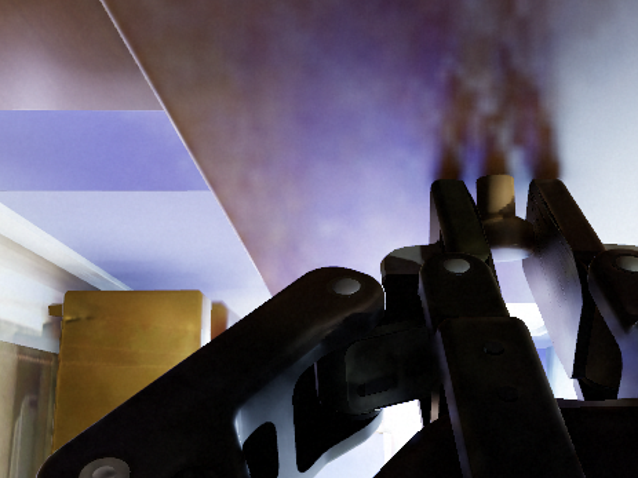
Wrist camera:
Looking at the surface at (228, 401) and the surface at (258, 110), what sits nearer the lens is the surface at (228, 401).
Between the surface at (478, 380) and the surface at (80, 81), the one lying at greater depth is the surface at (80, 81).
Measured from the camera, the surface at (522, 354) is 9.3cm away.
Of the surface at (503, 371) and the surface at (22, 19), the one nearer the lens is the surface at (503, 371).
